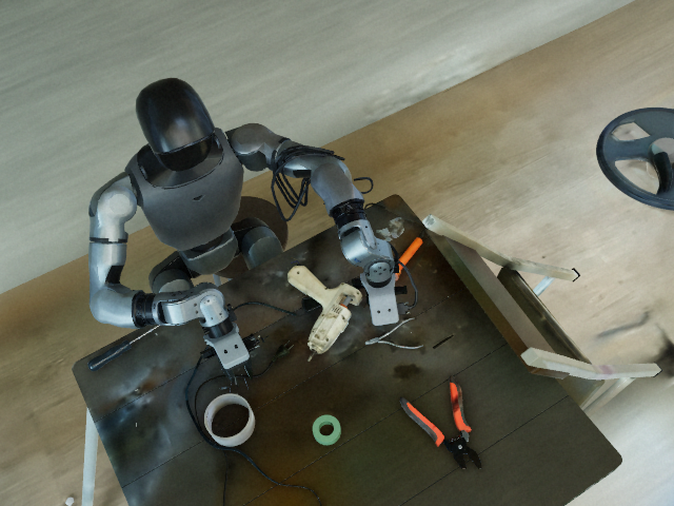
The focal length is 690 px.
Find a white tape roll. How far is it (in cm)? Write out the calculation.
Position in the image: (216, 403)
Opposite edges: (218, 397), (241, 443)
Size in the image = √((241 - 218)² + (443 - 397)²) = 51 px
True size ≈ 9.6 cm
Depth = focal length · true size / size in the image = 690 · 9.6 / 51 = 129.9 cm
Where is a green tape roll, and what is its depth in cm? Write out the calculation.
Position in the image: (320, 440)
Opposite edges: (326, 414), (326, 444)
Size in the image = 444 - 414 = 30 px
True size ≈ 5.5 cm
Depth = focal length · true size / size in the image = 690 · 5.5 / 30 = 126.5 cm
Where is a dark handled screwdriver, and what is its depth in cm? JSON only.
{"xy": [112, 352], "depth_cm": 138.5}
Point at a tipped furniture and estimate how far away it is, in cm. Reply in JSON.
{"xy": [510, 306], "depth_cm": 136.3}
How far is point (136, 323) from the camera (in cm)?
122.9
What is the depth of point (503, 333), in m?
1.25
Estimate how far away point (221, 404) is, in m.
1.31
